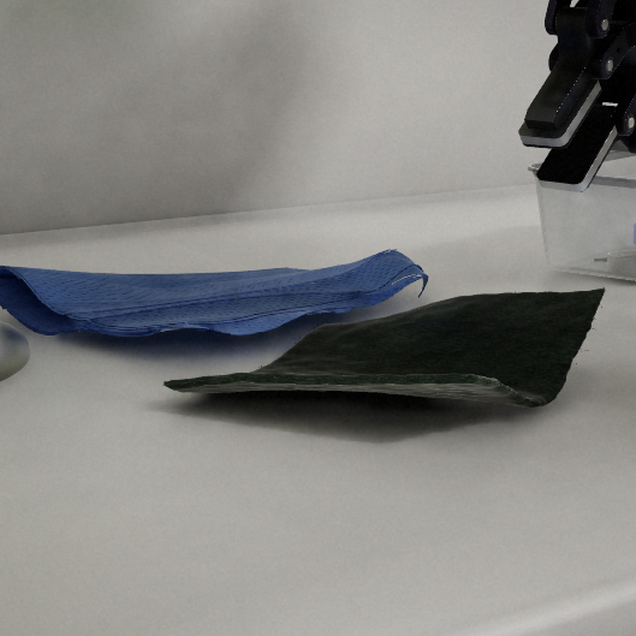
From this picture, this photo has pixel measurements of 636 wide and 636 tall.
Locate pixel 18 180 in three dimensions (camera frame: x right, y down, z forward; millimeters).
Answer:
(-163, -74, 1044)

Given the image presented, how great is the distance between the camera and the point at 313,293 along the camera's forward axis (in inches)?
33.78

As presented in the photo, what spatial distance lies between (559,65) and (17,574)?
388 millimetres

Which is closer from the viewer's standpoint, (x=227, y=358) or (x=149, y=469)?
(x=149, y=469)

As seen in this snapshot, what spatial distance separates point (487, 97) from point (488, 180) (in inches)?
2.18

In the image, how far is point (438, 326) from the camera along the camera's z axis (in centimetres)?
76.3

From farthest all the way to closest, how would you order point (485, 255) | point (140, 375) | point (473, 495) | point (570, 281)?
1. point (485, 255)
2. point (570, 281)
3. point (140, 375)
4. point (473, 495)

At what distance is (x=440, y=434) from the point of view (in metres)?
0.67

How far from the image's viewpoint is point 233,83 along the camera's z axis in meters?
1.13

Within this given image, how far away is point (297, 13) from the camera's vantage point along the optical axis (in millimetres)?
1153

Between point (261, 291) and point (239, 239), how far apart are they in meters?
0.21

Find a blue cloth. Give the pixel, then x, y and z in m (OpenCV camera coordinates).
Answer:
(40,301), at (-0.122, -0.007, 0.847)

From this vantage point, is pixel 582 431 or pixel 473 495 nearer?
pixel 473 495

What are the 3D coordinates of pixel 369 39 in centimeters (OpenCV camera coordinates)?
(3.2, -17.3, 119.5)

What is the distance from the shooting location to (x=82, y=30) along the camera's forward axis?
1.05 metres

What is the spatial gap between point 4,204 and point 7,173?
17 mm

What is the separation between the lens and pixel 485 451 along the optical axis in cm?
64.5

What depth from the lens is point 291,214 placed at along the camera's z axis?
117.2 centimetres
